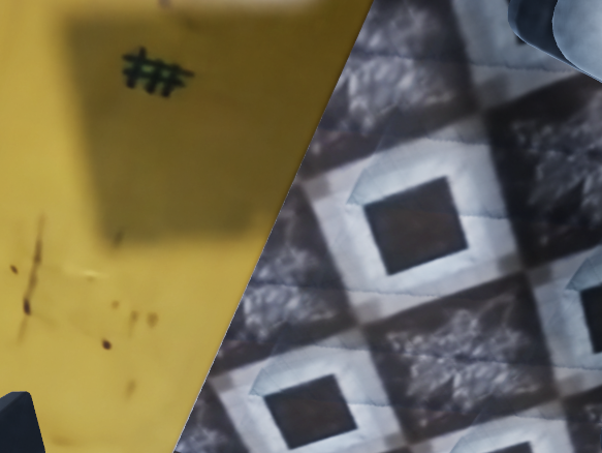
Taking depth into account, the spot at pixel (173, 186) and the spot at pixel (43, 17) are 0.06 metres apart.
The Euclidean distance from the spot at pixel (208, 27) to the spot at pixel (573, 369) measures 0.81 metres.
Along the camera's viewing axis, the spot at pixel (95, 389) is 0.28 metres out.
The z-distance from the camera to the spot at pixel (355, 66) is 0.73 metres.
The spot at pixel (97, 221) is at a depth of 0.24 metres.
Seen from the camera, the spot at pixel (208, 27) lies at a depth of 0.22 metres.
